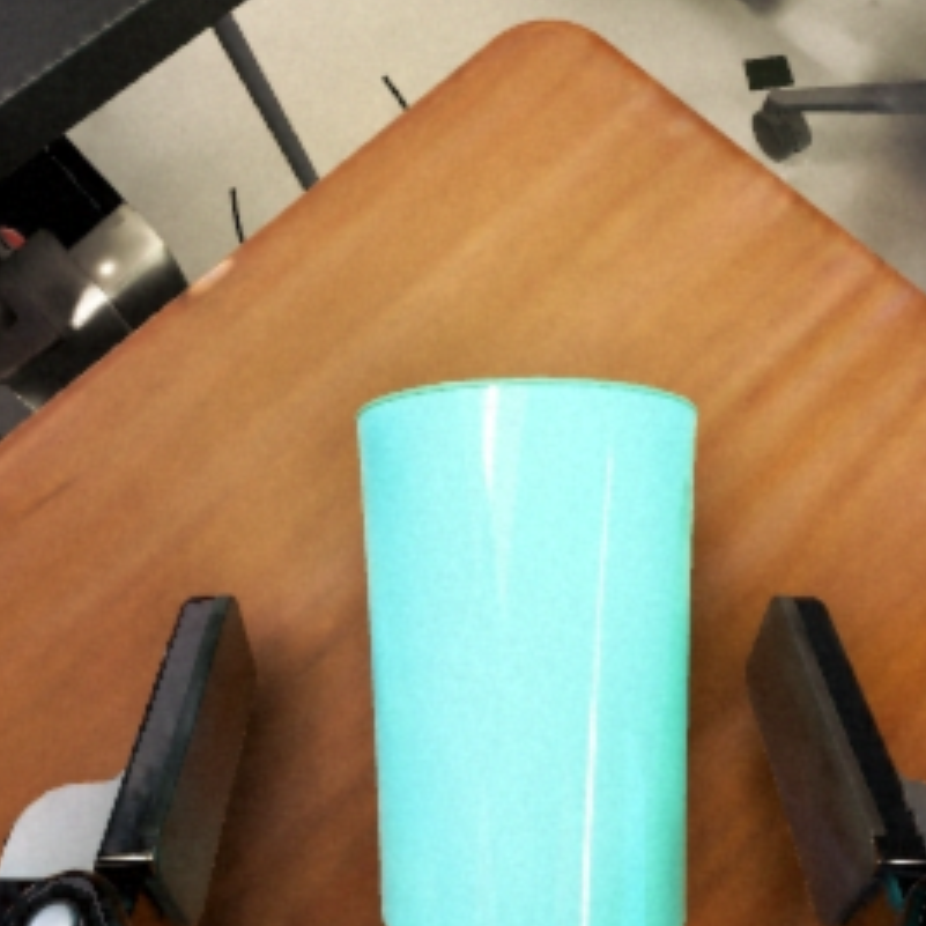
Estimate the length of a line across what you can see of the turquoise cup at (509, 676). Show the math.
Actual size ≈ 3.9 cm
Opposite edges: (371, 676), (685, 676)
Apparent size = 685 − 371 = 314 px
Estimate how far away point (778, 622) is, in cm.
11.2
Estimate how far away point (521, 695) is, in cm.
8.8
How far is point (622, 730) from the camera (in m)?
0.090
